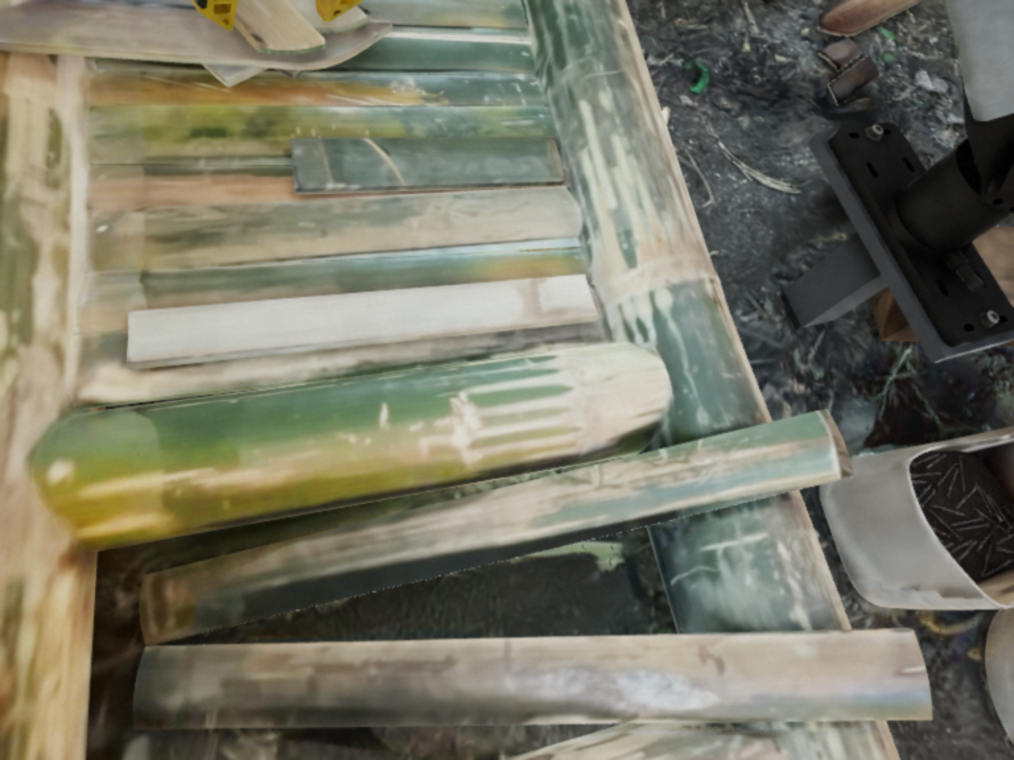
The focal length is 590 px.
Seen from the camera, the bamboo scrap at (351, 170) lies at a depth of 0.45 metres.
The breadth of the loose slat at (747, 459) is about 0.05 metres.
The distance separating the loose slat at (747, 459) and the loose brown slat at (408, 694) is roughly 0.26 metres.
